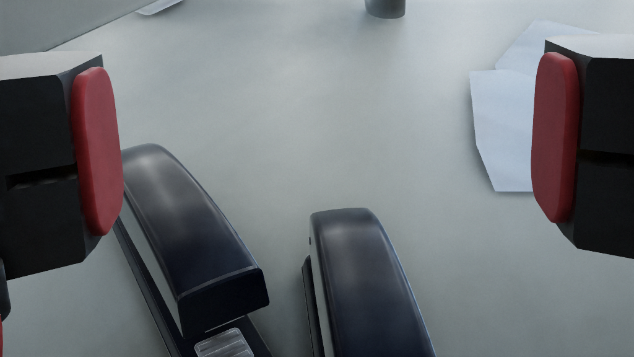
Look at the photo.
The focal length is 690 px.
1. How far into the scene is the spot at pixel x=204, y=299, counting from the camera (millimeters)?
202 millimeters
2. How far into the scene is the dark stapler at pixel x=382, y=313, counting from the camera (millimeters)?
189 millimeters
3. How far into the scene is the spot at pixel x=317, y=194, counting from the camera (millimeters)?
317 millimeters
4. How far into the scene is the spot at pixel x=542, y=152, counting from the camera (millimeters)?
152 millimeters
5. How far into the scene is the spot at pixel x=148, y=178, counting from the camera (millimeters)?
248 millimeters
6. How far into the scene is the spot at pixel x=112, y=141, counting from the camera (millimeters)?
156 millimeters
